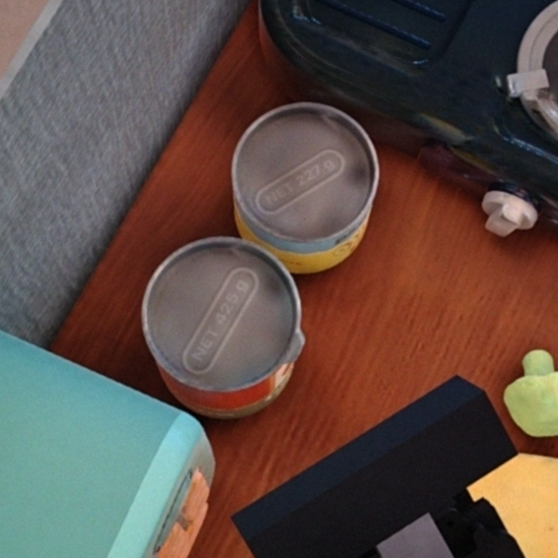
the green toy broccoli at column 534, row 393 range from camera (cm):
57.1
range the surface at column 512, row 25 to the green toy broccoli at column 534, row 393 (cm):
17.3
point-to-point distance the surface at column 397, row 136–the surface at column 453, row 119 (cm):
3.6
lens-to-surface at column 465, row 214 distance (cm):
62.8
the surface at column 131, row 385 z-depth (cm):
60.4
